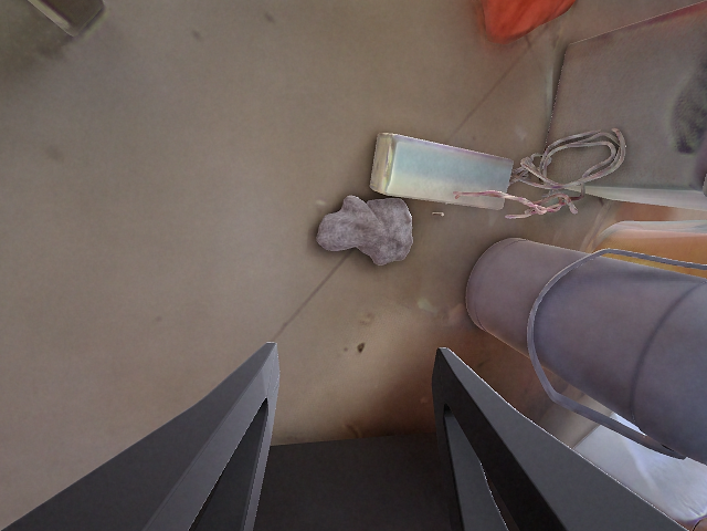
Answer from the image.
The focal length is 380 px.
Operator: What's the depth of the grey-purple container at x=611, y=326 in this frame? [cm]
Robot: 36 centimeters.
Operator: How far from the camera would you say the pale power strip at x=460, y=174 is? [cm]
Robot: 44 centimeters.
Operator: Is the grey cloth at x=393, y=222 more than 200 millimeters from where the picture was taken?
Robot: Yes.
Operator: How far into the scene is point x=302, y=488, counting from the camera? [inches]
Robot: 15 inches.
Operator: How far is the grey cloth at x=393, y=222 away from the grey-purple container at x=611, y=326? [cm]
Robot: 23 centimeters.
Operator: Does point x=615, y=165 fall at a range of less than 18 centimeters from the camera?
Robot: No.
